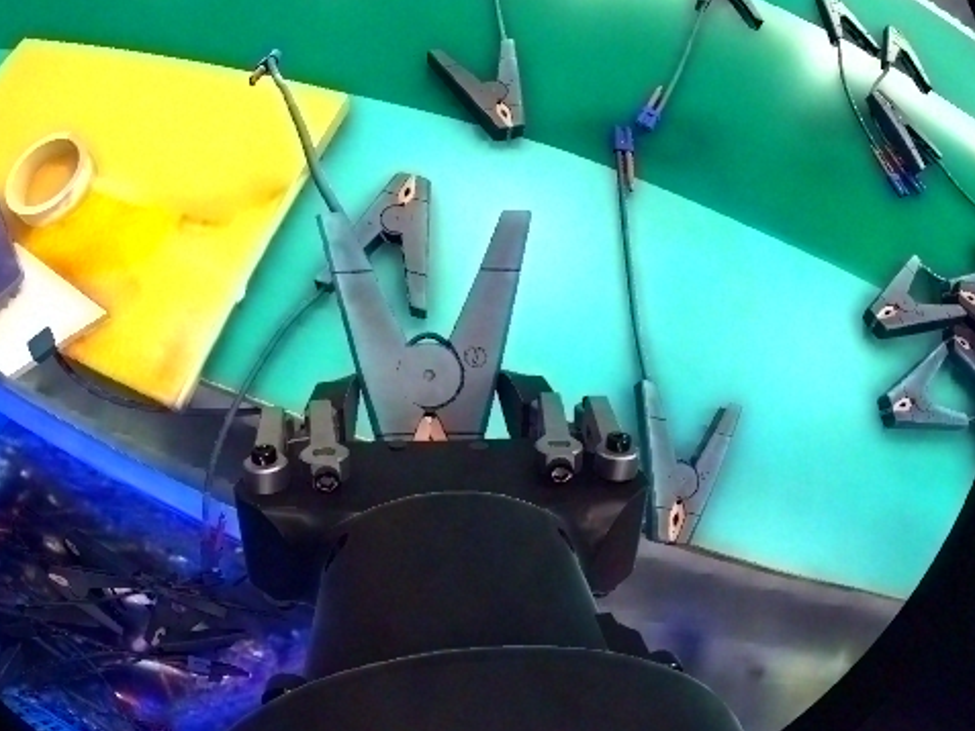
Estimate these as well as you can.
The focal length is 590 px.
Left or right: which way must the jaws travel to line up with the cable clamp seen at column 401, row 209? left
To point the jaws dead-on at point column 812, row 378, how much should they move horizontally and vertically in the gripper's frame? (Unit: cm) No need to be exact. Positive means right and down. 34, 6
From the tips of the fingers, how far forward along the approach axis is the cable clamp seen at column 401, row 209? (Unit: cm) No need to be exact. 24
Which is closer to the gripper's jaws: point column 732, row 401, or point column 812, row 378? point column 732, row 401
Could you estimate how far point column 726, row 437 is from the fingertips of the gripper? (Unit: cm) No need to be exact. 28
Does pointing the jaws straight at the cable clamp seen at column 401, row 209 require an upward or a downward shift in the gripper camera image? up
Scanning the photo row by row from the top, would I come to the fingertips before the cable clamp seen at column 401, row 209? no
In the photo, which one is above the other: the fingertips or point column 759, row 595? the fingertips
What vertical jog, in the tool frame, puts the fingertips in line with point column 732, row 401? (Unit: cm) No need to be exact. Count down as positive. 8
